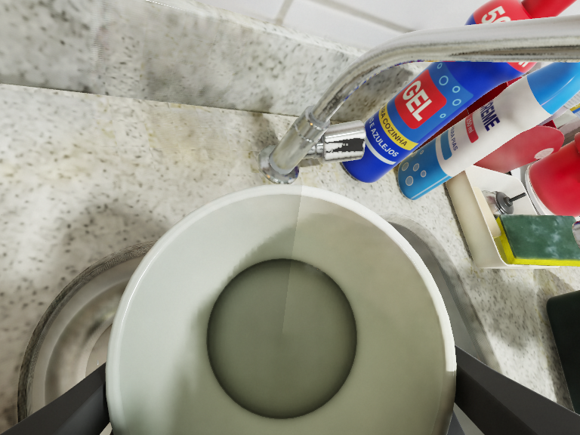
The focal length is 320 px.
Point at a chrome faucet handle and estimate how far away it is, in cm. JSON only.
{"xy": [350, 137], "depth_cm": 30.9}
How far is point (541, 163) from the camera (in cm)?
58.9
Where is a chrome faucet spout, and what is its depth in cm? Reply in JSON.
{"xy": [522, 47], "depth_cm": 13.6}
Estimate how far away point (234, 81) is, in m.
0.30
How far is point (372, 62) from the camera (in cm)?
21.2
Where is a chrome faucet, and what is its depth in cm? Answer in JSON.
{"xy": [286, 158], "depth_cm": 30.7}
